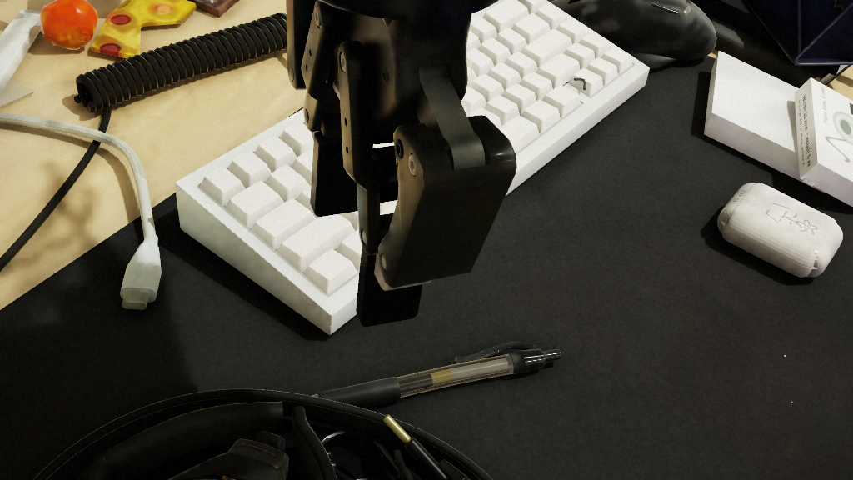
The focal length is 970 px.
[request] 5 cm of clearance, enough for the white rounded block? Answer yes or no.
[reply] No.
